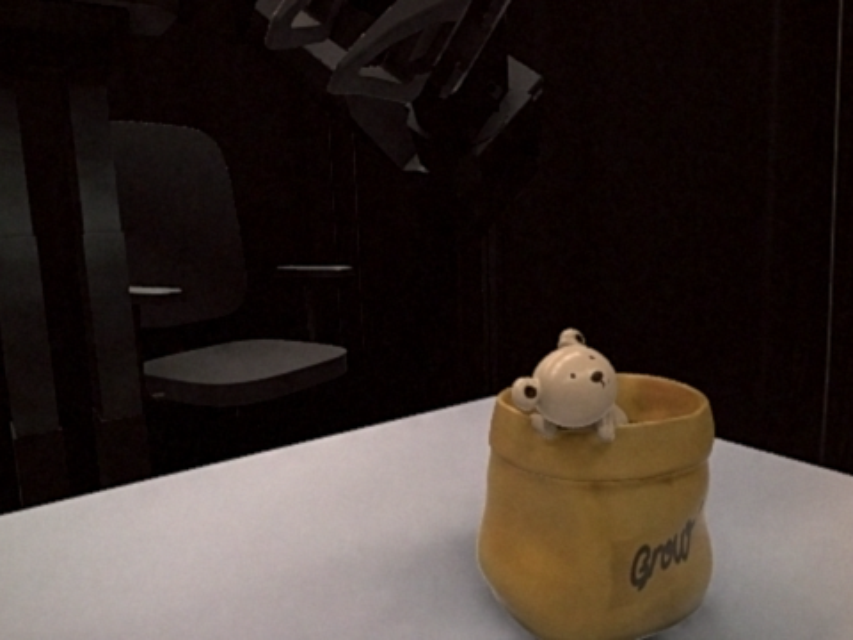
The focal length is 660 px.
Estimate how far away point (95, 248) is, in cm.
77.6
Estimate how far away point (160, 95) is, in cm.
204.9
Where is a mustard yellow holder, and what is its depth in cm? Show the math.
Location: (601, 496)
Opposite edges: (485, 484), (709, 484)
Size in the image = 709 − 485 = 224 px
Real size ≈ 7.6 cm
Distance = focal length × real size ÷ size in the image = 660 × 7.6 ÷ 224 = 22.4 cm
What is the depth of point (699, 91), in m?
1.45
